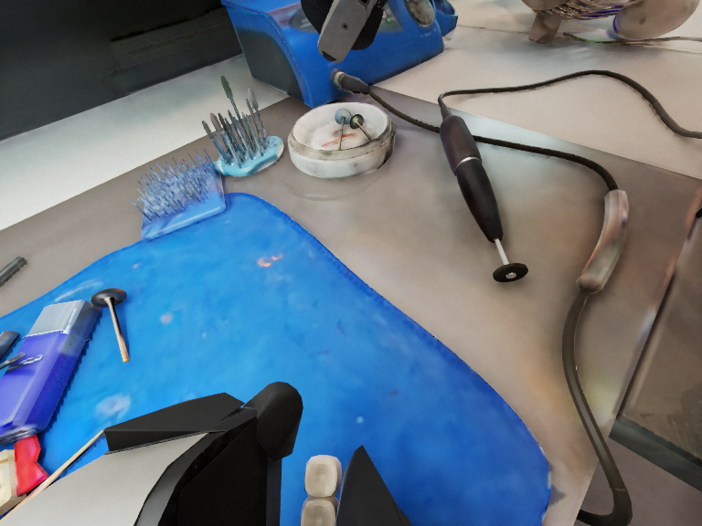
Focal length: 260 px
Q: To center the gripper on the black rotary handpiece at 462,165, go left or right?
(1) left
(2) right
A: (2)
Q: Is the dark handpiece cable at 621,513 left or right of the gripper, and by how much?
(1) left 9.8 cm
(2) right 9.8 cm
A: (2)
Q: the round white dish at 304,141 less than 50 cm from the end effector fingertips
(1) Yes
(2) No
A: (1)
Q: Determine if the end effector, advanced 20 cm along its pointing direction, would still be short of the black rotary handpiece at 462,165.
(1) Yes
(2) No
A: (2)
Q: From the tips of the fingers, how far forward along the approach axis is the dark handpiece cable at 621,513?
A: 1.8 cm
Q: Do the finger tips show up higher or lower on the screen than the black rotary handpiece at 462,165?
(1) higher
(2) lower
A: (2)
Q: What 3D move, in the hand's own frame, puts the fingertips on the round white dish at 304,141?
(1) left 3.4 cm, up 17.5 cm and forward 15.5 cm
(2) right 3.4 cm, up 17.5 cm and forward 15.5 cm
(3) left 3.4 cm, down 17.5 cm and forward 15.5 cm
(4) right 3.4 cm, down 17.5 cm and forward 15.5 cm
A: (1)
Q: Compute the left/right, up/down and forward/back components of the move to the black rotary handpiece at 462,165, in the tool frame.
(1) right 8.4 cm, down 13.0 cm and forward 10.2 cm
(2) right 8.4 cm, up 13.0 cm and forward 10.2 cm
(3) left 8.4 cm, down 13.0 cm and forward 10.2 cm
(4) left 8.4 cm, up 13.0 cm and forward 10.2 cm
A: (2)
